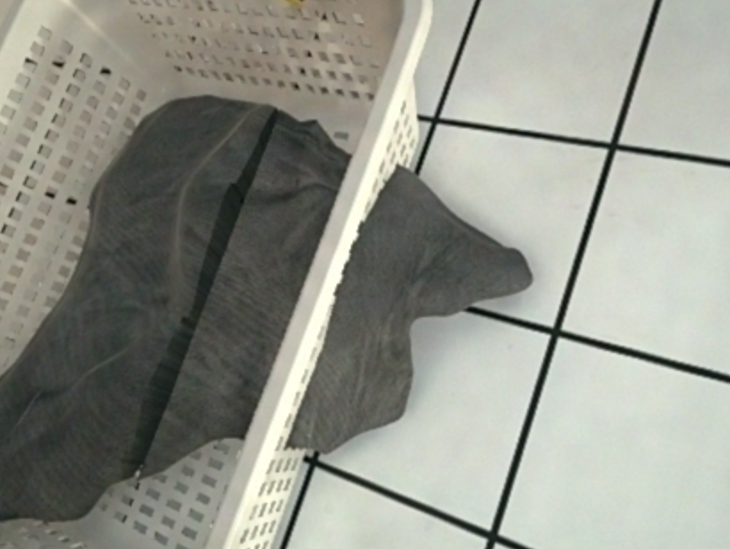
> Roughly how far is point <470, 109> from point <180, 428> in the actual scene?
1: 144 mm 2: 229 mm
2: 229 mm
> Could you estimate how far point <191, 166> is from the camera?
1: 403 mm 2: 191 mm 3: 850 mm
1: 403 mm
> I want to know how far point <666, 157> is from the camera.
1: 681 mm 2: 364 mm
2: 364 mm
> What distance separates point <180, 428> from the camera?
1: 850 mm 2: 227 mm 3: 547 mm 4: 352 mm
4: 352 mm
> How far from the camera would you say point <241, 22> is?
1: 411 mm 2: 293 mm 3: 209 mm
1: 411 mm
